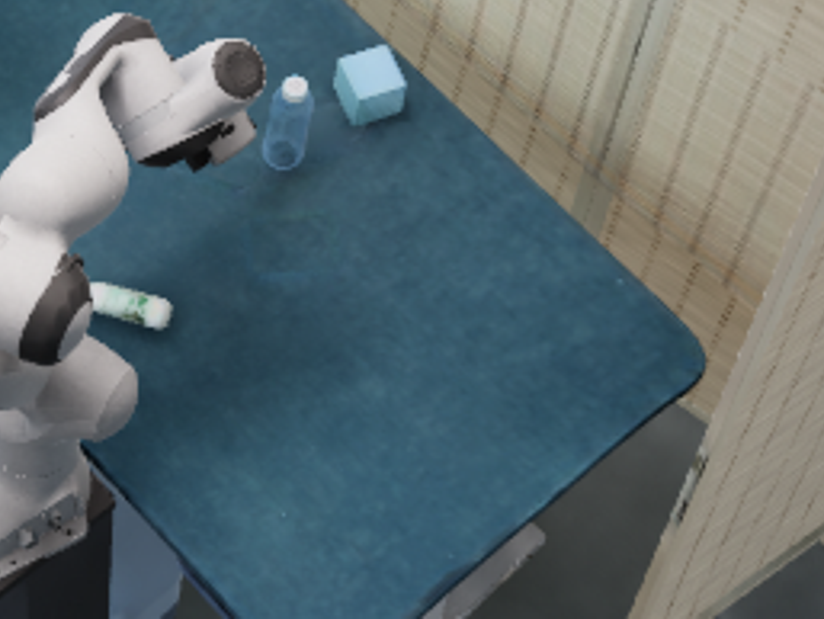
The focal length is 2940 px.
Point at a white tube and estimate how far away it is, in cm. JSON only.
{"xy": [149, 312], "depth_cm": 375.2}
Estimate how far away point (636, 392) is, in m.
3.781
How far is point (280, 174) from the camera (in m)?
3.916
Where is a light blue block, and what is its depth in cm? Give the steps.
Location: (373, 84)
Edge pixels: (354, 54), (384, 114)
Size in the image = sqrt((384 - 354)^2 + (114 - 54)^2) = 67 px
Real size ≈ 9.2 cm
Distance from the camera = focal length * real size / size in the image = 2940 * 9.2 / 67 = 403.7 cm
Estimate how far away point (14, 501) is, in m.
3.518
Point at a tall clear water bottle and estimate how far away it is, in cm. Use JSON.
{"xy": [290, 152], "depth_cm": 387.8}
